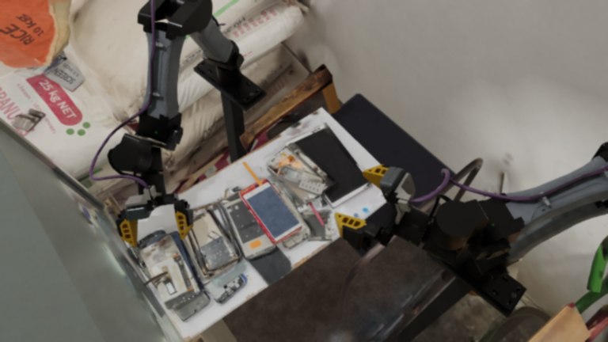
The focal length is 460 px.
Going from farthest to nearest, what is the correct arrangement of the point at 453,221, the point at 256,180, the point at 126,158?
1. the point at 256,180
2. the point at 126,158
3. the point at 453,221

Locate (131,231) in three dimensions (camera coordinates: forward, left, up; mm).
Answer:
(959, 356, -125)

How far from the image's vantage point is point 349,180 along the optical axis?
1.132m

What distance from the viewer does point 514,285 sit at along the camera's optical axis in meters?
1.009

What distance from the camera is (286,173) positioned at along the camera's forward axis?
1.089 meters

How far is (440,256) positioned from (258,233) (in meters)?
0.442

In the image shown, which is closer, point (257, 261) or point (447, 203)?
point (447, 203)

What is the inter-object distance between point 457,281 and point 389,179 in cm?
49.8

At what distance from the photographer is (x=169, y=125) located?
3.123ft

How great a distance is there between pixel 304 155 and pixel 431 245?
0.481 meters

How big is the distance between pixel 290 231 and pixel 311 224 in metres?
0.069

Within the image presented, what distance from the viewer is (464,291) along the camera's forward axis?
3.568 ft

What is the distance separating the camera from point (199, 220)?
3.452ft

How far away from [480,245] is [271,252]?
469mm

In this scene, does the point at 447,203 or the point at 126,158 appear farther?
the point at 126,158

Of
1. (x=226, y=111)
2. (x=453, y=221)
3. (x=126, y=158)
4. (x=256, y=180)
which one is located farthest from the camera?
(x=226, y=111)

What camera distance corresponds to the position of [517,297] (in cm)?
99.5

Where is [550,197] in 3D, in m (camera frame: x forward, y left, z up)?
(0.721, -0.384, -0.041)

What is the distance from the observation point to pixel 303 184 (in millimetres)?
1078

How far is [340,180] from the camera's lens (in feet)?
3.710

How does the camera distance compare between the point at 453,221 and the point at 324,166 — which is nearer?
the point at 453,221

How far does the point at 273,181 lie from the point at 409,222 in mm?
460

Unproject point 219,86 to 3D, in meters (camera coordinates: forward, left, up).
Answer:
(1.274, 0.232, 0.232)
